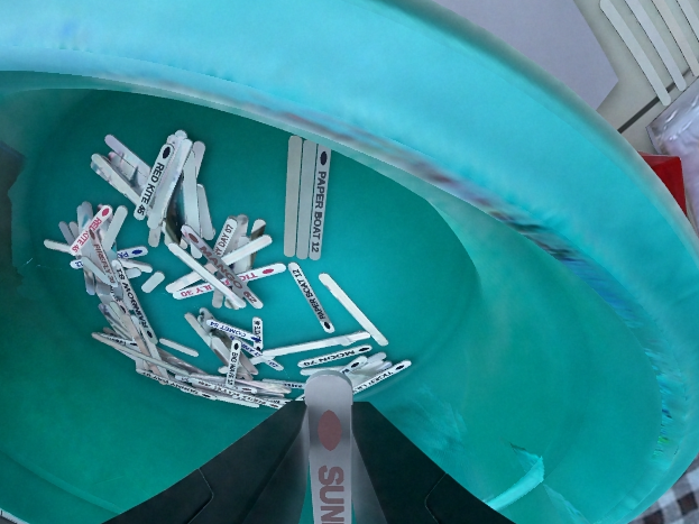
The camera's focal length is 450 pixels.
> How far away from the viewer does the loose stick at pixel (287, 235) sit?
approx. 365 millimeters
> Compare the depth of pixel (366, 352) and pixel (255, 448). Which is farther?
pixel (366, 352)
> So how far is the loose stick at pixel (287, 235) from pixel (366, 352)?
approx. 173 millimeters
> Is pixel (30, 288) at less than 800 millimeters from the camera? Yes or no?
yes
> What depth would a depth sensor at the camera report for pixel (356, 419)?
approx. 79 millimeters
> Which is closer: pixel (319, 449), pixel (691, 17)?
pixel (319, 449)
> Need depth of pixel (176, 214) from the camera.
approx. 344 millimeters
